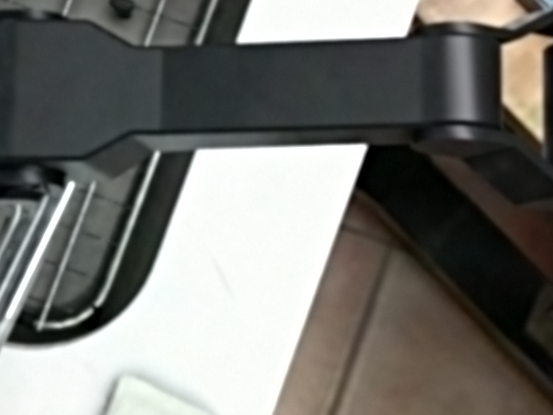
Query: Does the gap between the lens and the silver wire dish rack @ (33, 226) exceed 30 inches? Write 1 for yes and 0 for no.
Result: 1
Query: How far away does pixel (14, 49) sit from the point where this was shot (inches)?
Result: Approximately 31.6 inches.
Query: please estimate depth for pixel (427, 150)
Answer in inches.
Result: Approximately 31.2 inches.
Query: What is the Euclidean distance between pixel (427, 150) and the silver wire dish rack @ (33, 226) (inches)?
Result: Approximately 11.2 inches.
Query: Along the viewing direction, how far away is pixel (437, 55) (inches)?
Result: Approximately 30.5 inches.
Query: How far is pixel (151, 47) from me, looking through this camera (inches)?
Result: Approximately 31.6 inches.
